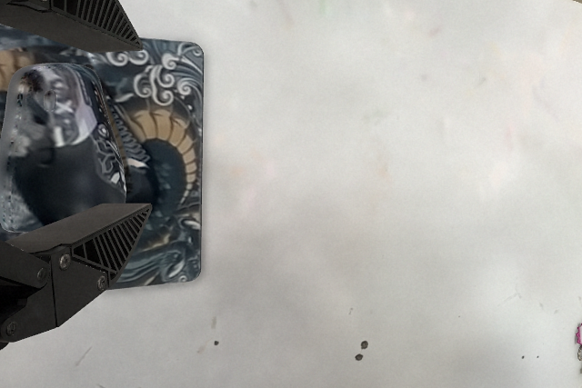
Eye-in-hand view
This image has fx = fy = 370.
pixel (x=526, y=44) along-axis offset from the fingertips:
0.23 m
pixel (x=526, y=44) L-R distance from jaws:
Right: 0.32 m
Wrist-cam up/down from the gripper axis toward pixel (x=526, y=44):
Up
